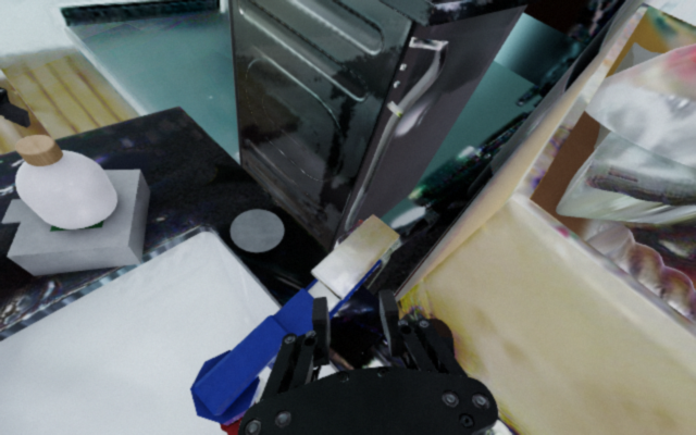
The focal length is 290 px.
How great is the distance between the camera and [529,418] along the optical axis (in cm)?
36.3

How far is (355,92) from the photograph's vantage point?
22.71 inches

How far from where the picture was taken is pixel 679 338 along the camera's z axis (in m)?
0.175

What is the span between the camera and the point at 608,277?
0.186 meters

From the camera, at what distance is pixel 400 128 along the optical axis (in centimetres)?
70.1

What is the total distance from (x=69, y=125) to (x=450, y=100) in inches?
64.35

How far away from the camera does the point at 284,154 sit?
0.858 meters

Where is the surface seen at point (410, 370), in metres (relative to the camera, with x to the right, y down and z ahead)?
(0.025, 0.061, 0.115)

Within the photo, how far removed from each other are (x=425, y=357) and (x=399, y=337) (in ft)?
0.056

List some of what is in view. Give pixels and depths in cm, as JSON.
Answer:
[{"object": "case", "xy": [113, 238], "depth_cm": 35.1}, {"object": "grey disc", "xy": [256, 238], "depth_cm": 41.4}, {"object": "white bottle", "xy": [88, 196], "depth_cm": 32.4}, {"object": "tap", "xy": [363, 251], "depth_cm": 28.4}]

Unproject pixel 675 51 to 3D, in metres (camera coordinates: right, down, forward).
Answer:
(0.348, -0.176, 0.307)

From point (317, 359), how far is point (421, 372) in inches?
1.92

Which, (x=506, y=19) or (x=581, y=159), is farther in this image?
(x=506, y=19)

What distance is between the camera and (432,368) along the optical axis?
0.119 metres

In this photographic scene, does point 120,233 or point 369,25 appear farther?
point 369,25

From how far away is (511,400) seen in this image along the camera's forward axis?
371 mm

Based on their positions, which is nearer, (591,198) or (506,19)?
(591,198)

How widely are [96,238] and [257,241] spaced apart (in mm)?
184
